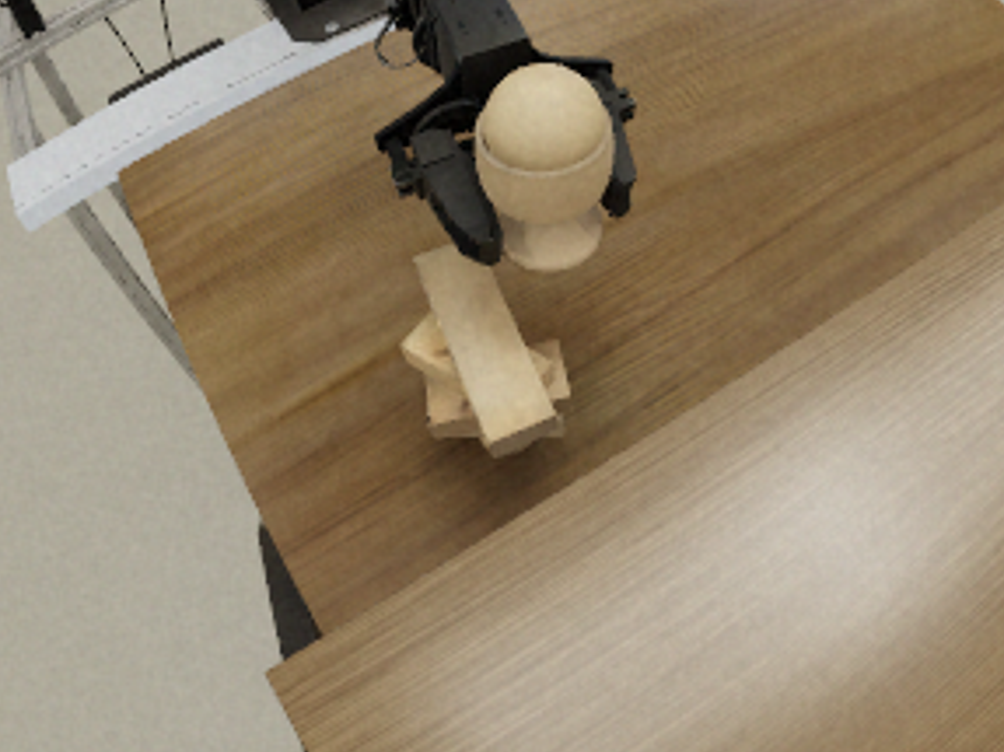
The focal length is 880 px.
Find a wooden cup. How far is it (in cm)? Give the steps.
Pixel: (533, 215)
Opposite edges: (482, 188), (605, 188)
Size in the image = 605 − 482 = 123 px
Actual size ≈ 4.2 cm
Distance = focal length × actual size / size in the image = 880 × 4.2 / 123 = 30.0 cm
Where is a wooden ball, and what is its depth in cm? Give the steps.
Pixel: (522, 127)
Opposite edges: (482, 117), (605, 117)
Size in the image = 605 − 482 = 123 px
Actual size ≈ 4.1 cm
Distance = focal length × actual size / size in the image = 880 × 4.1 / 123 = 29.3 cm
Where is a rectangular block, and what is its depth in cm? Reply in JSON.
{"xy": [467, 309], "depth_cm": 35.8}
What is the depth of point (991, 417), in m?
0.289
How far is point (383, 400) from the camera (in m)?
0.437
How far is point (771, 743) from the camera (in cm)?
23.8
